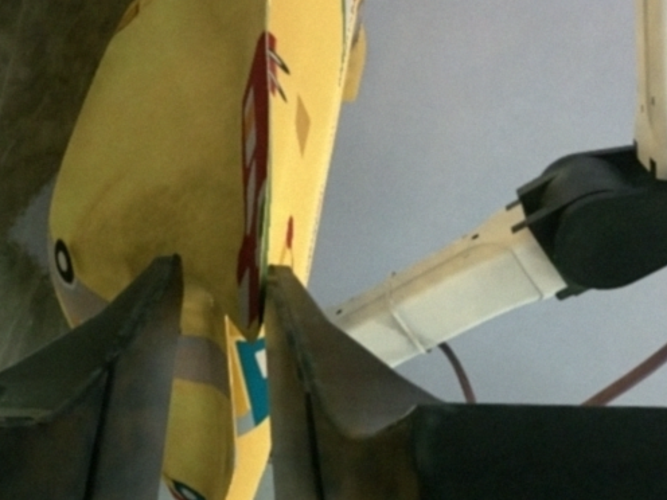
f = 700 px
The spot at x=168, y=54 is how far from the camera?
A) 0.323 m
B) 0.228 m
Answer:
B)
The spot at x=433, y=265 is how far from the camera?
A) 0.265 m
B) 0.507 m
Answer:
B)
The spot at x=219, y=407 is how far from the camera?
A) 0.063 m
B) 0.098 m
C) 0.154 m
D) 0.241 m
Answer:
D)
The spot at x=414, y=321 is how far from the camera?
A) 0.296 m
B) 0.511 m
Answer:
B)
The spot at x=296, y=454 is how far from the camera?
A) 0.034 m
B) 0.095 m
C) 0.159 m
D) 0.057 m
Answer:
B)
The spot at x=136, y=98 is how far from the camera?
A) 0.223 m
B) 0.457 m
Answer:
A)
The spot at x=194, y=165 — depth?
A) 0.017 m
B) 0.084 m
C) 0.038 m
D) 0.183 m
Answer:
D)
